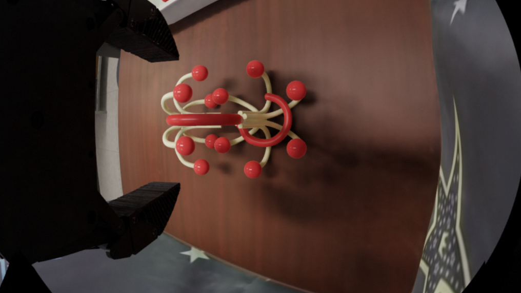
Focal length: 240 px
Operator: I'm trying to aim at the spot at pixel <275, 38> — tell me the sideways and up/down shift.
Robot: right: 0.084 m, up: 0.101 m
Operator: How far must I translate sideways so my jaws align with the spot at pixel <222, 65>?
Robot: right: 0.010 m
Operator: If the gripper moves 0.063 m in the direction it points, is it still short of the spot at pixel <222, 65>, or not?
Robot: yes
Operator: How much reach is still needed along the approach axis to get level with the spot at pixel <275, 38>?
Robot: 0.095 m
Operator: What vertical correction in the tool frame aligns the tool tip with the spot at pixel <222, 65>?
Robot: up: 0.078 m
